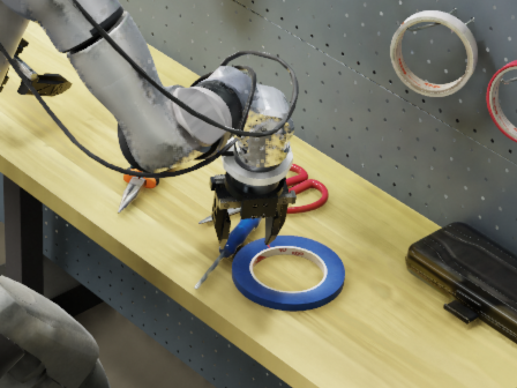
Planning a pinch grasp on the white tape roll at (431, 89): how wide is it?
0.3 ft.

I'd like the distance from the camera to the blue tape roll at (256, 291).
6.2 ft.

Can you estimate how far the blue screwdriver at (232, 241) is from the blue tape roll at (256, 291)?
0.3 ft.

